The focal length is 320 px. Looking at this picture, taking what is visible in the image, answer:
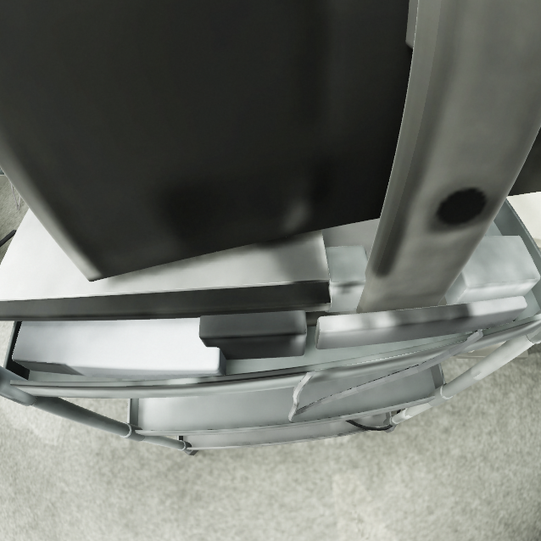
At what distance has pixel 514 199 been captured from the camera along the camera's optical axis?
460 mm

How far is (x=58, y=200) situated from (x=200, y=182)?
0.324 ft

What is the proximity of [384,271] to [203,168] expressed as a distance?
151mm

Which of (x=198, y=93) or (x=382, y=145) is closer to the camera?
(x=198, y=93)

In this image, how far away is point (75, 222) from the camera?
0.195 metres

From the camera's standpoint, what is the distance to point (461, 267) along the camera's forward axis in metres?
0.233

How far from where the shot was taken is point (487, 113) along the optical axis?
0.121 metres

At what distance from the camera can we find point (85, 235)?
0.207 meters

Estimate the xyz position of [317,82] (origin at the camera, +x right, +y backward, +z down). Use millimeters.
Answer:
(28, -159, -107)

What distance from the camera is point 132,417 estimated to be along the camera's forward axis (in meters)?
0.554

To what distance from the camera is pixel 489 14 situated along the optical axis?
0.264ft

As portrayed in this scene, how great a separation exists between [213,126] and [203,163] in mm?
26

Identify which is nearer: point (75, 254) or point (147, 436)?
point (75, 254)

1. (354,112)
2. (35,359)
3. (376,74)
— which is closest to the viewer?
(376,74)

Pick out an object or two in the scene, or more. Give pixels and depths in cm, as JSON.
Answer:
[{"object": "long grey bar", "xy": [456, 318], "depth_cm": 25.6}, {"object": "flat slab", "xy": [297, 298], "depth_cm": 25.5}]

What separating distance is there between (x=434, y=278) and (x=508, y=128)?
0.144 meters

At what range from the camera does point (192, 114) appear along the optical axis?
16.0 cm

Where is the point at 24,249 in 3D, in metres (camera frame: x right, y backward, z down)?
(-0.302, -0.309, -0.028)
